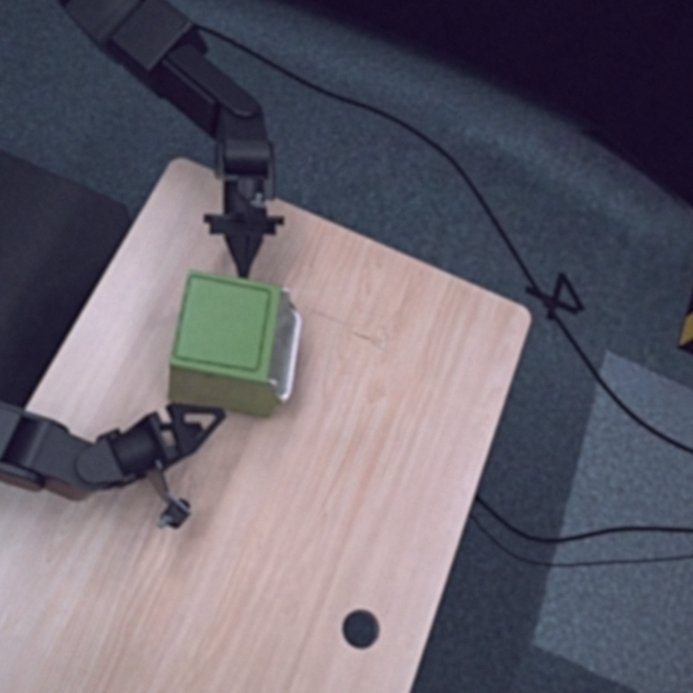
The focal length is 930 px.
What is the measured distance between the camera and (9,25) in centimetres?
221.4

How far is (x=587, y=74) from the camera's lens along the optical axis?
233.5 centimetres

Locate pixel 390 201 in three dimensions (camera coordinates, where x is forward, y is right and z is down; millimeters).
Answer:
(2221, 104, -344)

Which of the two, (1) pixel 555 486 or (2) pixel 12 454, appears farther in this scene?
(1) pixel 555 486

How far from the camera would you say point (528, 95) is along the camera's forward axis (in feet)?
8.005

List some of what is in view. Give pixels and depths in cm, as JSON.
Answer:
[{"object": "green box", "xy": [235, 332], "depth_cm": 119.4}]

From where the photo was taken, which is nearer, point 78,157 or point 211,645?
point 211,645

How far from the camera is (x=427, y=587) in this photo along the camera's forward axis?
123.7 cm

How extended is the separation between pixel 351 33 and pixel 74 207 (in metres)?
0.986

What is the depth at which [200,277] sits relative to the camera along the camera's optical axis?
1220 mm

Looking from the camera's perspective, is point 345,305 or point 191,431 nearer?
point 191,431

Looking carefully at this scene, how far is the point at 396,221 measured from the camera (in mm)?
2202

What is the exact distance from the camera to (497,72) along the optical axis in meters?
2.438

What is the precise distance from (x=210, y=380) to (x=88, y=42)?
136.8 centimetres

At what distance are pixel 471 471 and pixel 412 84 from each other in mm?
1354

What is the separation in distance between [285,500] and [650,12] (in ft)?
4.924

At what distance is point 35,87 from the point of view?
2.158m

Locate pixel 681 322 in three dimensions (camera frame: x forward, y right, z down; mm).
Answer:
(2244, 810, -58)
